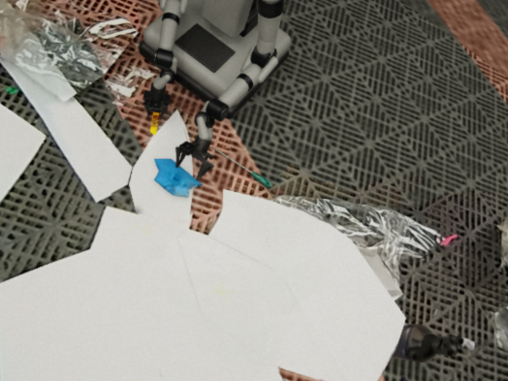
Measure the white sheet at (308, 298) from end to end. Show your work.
True size ≈ 78.9 cm
Endpoints: (209, 231), (392, 355)
Size in pixels = sqrt((392 - 209)^2 + (355 - 231)^2) = 221 px
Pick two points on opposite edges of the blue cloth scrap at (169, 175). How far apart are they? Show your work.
True size ≈ 17.3 cm
Endpoints: (155, 163), (188, 191)
Size in pixels = sqrt((188 - 155)^2 + (191 - 163)^2) = 43 px
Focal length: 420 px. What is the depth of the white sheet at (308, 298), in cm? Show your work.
Distance = focal length * true size / size in pixels = 420 * 78.9 / 221 = 149.9 cm
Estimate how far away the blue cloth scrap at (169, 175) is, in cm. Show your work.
Distance = focal length * true size / size in pixels = 420 * 17.3 / 43 = 169.0 cm
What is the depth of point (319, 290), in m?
1.54
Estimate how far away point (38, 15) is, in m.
1.67
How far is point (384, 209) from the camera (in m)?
1.84
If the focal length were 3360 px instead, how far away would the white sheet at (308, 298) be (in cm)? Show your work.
Distance = focal length * true size / size in pixels = 3360 * 78.9 / 221 = 1199.6 cm
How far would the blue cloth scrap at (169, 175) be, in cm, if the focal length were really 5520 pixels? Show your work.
Distance = focal length * true size / size in pixels = 5520 * 17.3 / 43 = 2220.8 cm
